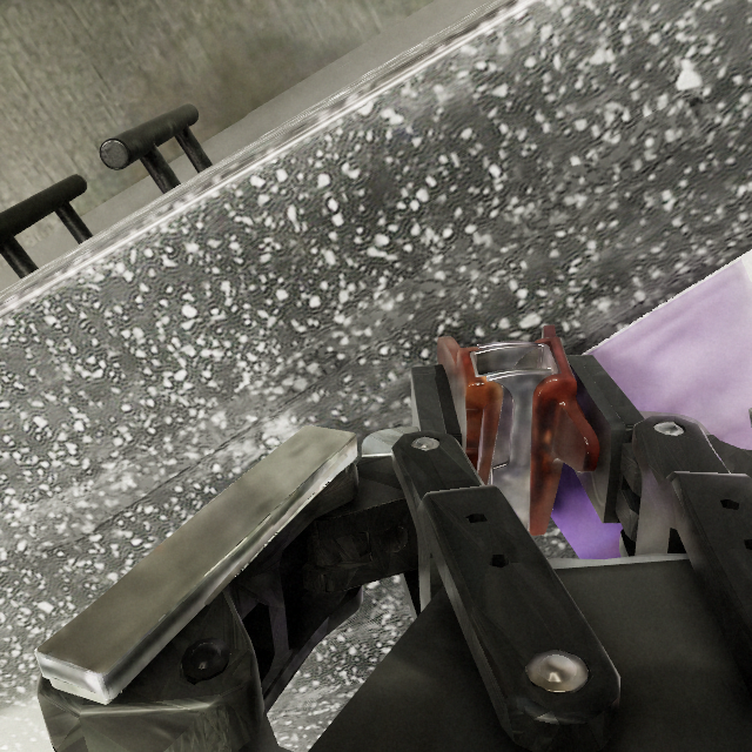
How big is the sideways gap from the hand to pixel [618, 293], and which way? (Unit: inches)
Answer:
right: 1.1 inches
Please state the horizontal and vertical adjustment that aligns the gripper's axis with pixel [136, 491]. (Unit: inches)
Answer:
left: 3.5 inches; down: 1.1 inches
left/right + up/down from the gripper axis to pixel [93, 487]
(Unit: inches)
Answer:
left: 4.0 inches; down: 1.0 inches
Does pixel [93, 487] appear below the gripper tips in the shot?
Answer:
yes
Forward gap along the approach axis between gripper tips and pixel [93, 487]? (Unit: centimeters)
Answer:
~0.5 centimeters
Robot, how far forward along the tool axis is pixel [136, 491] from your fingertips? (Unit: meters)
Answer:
~0.006 meters
